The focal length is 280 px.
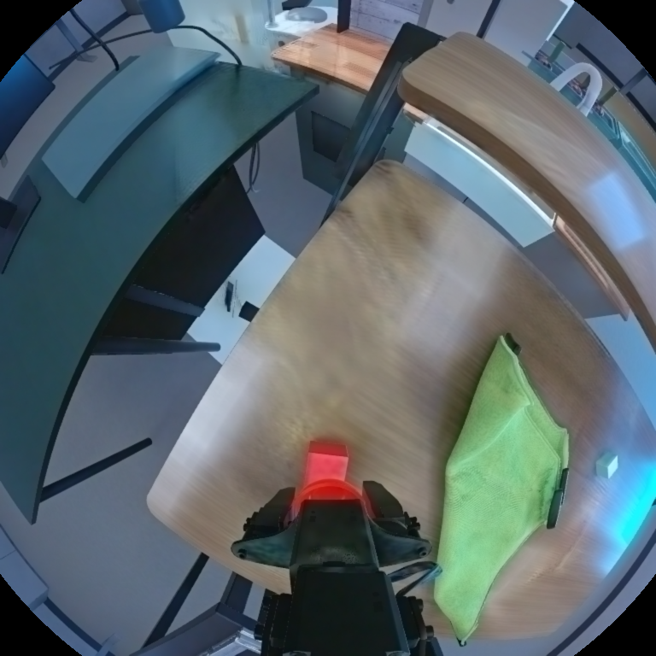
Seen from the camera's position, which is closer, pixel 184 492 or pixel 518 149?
pixel 518 149

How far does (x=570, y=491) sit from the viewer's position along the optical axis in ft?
0.690

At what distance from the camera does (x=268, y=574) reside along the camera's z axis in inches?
8.03

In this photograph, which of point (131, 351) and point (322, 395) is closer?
point (322, 395)

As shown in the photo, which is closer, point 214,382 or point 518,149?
point 518,149

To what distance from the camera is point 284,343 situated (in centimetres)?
22.0

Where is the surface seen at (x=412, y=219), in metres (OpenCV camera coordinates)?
(0.075, -0.096, 0.229)

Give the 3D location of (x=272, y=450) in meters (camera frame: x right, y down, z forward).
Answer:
(-0.045, 0.101, 0.214)

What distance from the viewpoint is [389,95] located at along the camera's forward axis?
146 millimetres

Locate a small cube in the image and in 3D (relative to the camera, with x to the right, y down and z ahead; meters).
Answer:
[607, 469], at (0.340, 0.172, 0.190)

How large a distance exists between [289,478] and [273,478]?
0.013m

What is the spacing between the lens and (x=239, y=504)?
0.689 ft

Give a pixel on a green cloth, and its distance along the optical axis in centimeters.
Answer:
(482, 496), 20.1 centimeters

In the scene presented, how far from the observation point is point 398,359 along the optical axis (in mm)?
220

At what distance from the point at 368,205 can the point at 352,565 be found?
9.64 inches

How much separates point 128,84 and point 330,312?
24.36 inches

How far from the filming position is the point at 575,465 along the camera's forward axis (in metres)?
0.213

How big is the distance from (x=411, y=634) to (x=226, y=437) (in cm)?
20.6

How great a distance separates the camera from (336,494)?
17.6 cm
